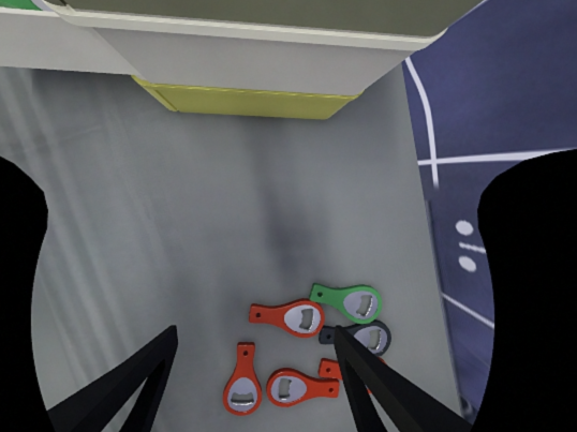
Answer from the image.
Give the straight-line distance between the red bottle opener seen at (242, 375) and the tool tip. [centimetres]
approx. 19.7 cm

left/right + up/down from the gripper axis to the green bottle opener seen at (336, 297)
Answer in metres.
right by 0.095 m, then down by 0.075 m

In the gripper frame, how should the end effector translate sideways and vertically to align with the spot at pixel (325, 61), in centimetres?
right by 4.2 cm, then up by 15.6 cm

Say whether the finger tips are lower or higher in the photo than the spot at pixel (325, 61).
lower

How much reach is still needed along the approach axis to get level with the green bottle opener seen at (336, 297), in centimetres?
approx. 12.2 cm

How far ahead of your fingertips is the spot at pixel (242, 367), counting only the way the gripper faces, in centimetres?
approx. 10.2 cm

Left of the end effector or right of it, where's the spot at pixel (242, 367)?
left

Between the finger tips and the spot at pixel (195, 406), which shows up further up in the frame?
the finger tips

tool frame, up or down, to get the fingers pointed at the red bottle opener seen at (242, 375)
down

